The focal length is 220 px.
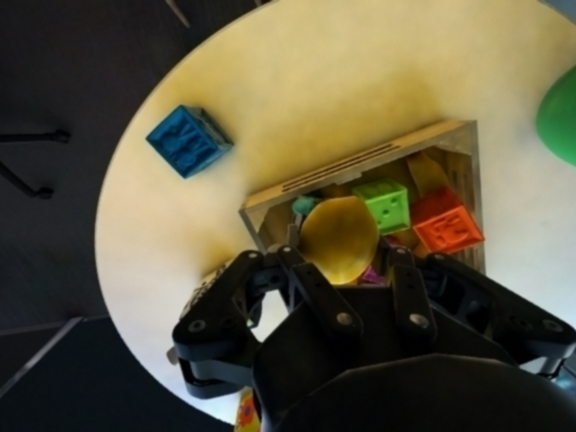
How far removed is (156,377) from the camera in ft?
1.555

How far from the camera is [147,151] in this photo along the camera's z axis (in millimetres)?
297

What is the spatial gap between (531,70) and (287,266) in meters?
0.384

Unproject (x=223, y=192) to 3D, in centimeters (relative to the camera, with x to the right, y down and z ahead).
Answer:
(-9.0, -3.3, 31.8)

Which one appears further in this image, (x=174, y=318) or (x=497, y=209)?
(x=174, y=318)

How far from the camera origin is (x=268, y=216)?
32.5 cm

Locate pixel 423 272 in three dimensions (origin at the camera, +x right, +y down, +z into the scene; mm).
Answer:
(74, 31, 118)

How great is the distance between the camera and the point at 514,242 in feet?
1.136

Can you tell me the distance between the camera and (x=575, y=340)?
0.230 feet

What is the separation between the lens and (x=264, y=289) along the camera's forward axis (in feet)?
0.399

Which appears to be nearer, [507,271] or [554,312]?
[507,271]

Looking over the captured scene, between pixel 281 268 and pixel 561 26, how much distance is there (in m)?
0.414

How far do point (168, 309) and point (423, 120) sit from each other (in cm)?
49.4

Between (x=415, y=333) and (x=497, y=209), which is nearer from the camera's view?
(x=415, y=333)

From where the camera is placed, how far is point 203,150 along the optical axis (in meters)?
0.247

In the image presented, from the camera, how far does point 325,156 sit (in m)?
0.297

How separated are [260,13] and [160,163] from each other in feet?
0.695
